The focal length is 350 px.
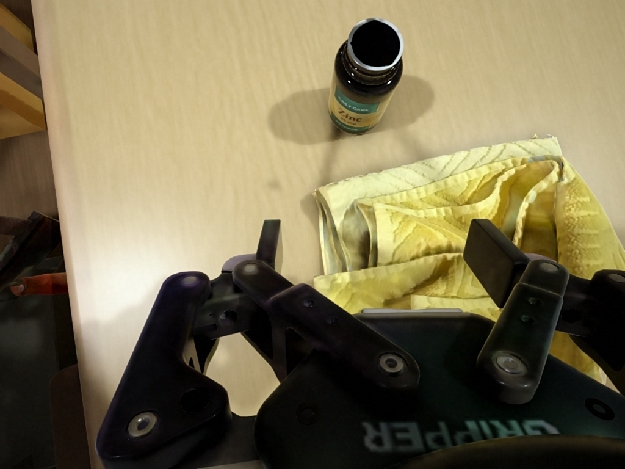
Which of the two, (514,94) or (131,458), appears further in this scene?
(514,94)

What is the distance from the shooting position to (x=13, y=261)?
0.327 metres

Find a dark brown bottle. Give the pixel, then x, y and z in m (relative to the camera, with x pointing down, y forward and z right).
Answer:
[352, 105], at (-0.092, 0.248, 0.029)

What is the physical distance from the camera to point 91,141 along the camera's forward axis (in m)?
0.290

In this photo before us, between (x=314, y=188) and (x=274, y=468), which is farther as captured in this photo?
(x=314, y=188)

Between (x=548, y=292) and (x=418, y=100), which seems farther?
(x=418, y=100)

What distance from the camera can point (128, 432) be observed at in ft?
0.213

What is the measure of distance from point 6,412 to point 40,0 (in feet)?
2.769

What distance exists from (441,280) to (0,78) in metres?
1.241

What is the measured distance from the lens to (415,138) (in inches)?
11.74

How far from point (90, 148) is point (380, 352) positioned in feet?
1.010

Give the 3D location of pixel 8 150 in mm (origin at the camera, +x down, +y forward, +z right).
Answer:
(-257, 1058, -930)

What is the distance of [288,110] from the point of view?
0.298 m

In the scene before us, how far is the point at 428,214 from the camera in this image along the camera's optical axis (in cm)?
26.2

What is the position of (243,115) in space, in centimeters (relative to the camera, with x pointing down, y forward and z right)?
(-10.2, 29.6, -5.9)

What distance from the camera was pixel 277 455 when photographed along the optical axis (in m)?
0.064

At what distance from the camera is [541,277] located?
10.9 centimetres
